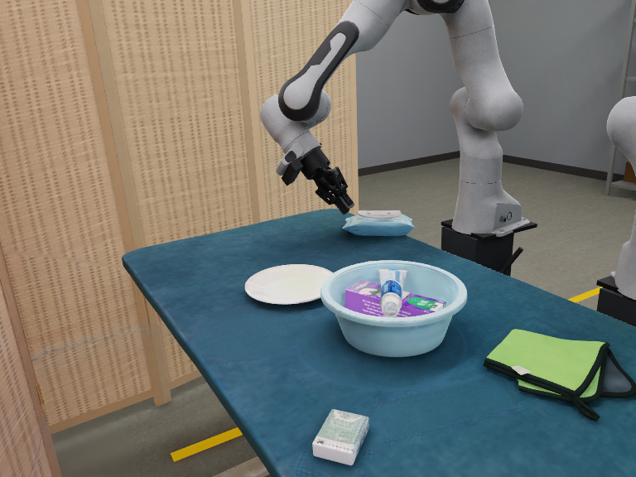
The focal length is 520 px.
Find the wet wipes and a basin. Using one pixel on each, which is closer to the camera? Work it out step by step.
Wet wipes: at (360, 225), depth ≈ 144.7 cm
Basin: at (398, 341), depth ≈ 85.9 cm
Compare the depths: 85.9 < 144.7
Answer: basin
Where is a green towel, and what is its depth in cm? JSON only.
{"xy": [573, 379], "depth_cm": 77.2}
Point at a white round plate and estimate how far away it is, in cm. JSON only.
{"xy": [269, 286], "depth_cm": 116.5}
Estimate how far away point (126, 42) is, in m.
1.611
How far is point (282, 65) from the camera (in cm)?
198.2
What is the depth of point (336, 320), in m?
1.016
